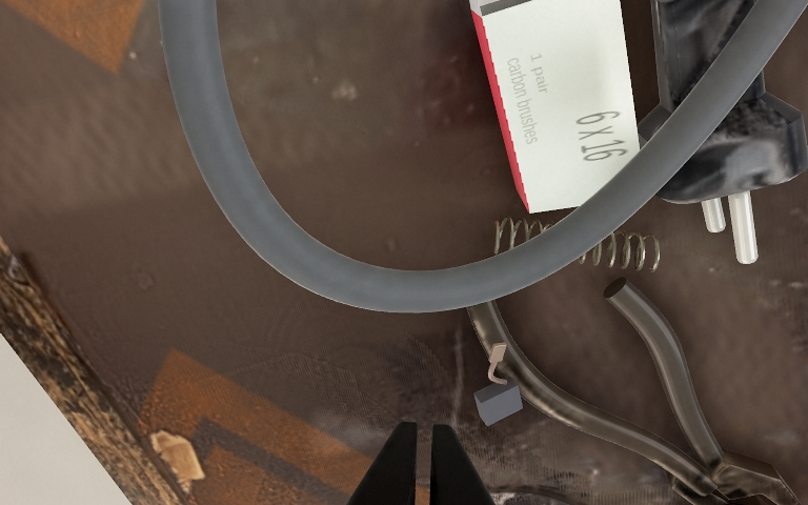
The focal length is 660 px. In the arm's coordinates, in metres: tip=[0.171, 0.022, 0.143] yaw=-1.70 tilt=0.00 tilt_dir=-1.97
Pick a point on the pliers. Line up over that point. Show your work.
Pliers: pixel (742, 480)
Spot straight below the gripper: (429, 238)
Offset right in the image ~ 0.103 m
Offset up in the image ~ -0.079 m
Image right, in the arm's axes = (cos(yaw), sin(yaw)) = (cos(-1.70), sin(-1.70)) = (-0.129, -0.992)
Image up, in the arm's axes = (-sin(yaw), cos(yaw)) = (0.992, -0.129)
Move = offset right * image right + offset up * image up = 0.103 * (-0.129, -0.992) + (-0.079) * (0.992, -0.129) = (-0.092, -0.092) m
New position = tip + move = (0.171, 0.022) + (-0.092, -0.092) = (0.079, -0.070) m
Length of the move = sqrt((-0.092)**2 + (-0.092)**2) = 0.130 m
Lined up before moving (within 0.02 m)? 0.130 >= 0.02, so no
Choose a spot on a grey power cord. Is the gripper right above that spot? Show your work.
Grey power cord: pixel (701, 105)
Spot straight below the gripper: (429, 238)
Offset right in the image ~ 0.053 m
Offset up in the image ~ 0.049 m
Image right, in the arm's axes = (cos(yaw), sin(yaw)) = (cos(-1.70), sin(-1.70)) = (-0.129, -0.992)
Image up, in the arm's axes = (-sin(yaw), cos(yaw)) = (0.992, -0.129)
Move = offset right * image right + offset up * image up = 0.053 * (-0.129, -0.992) + 0.049 * (0.992, -0.129) = (0.042, -0.059) m
New position = tip + move = (0.171, 0.022) + (0.042, -0.059) = (0.213, -0.037) m
Length of the move = sqrt(0.042**2 + (-0.059)**2) = 0.072 m
Lined up (within 0.02 m)? 0.072 >= 0.02, so no
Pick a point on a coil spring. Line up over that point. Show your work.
Coil spring: pixel (627, 236)
Spot straight below the gripper: (429, 238)
Offset right in the image ~ 0.054 m
Offset up in the image ~ 0.006 m
Image right, in the arm's axes = (cos(yaw), sin(yaw)) = (cos(-1.70), sin(-1.70)) = (-0.129, -0.992)
Image up, in the arm's axes = (-sin(yaw), cos(yaw)) = (0.992, -0.129)
Move = offset right * image right + offset up * image up = 0.054 * (-0.129, -0.992) + 0.006 * (0.992, -0.129) = (-0.001, -0.054) m
New position = tip + move = (0.171, 0.022) + (-0.001, -0.054) = (0.170, -0.032) m
Length of the move = sqrt((-0.001)**2 + (-0.054)**2) = 0.054 m
Lined up before moving (within 0.02 m)? 0.054 >= 0.02, so no
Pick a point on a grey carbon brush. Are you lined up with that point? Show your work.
Grey carbon brush: pixel (493, 410)
Spot straight below the gripper: (429, 238)
Offset right in the image ~ 0.020 m
Offset up in the image ~ -0.045 m
Image right, in the arm's axes = (cos(yaw), sin(yaw)) = (cos(-1.70), sin(-1.70)) = (-0.129, -0.992)
Image up, in the arm's axes = (-sin(yaw), cos(yaw)) = (0.992, -0.129)
Move = offset right * image right + offset up * image up = 0.020 * (-0.129, -0.992) + (-0.045) * (0.992, -0.129) = (-0.047, -0.014) m
New position = tip + move = (0.171, 0.022) + (-0.047, -0.014) = (0.124, 0.008) m
Length of the move = sqrt((-0.047)**2 + (-0.014)**2) = 0.049 m
Lined up (within 0.02 m)? 0.049 >= 0.02, so no
